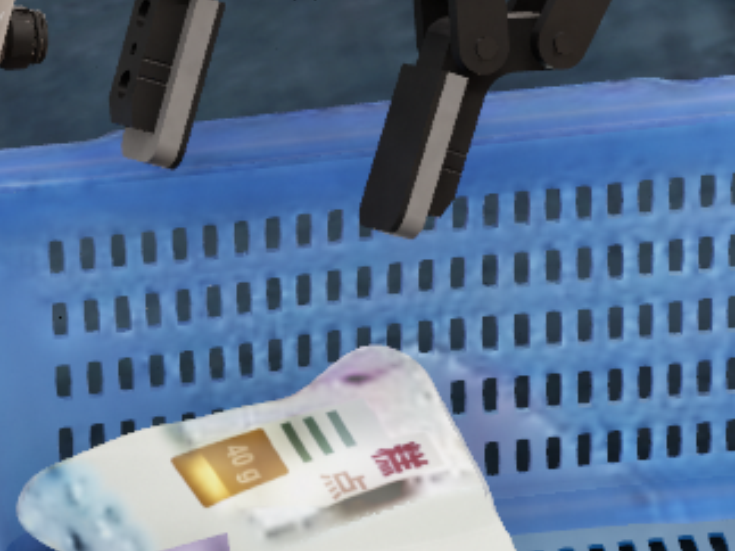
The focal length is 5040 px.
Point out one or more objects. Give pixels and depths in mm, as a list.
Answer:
- white snack packet (403, 536): 1175 mm

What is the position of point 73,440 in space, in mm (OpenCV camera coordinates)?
(-69, 39, 1193)

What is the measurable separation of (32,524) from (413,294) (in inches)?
4.13

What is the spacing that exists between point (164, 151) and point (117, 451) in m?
0.117

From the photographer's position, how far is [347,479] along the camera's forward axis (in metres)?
1.175

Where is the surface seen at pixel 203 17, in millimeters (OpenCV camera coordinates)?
(-35, -55, 1082)

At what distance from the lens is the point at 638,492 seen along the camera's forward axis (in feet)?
4.027

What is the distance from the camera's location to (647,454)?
4.102 feet

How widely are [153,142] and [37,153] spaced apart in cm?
9.1

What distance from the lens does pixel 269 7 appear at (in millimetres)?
1392

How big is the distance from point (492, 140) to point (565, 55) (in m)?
0.068

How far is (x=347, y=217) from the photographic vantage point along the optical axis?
1181mm

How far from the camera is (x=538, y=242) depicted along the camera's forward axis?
3.921 ft

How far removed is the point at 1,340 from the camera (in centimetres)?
117.6

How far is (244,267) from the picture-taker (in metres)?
1.182
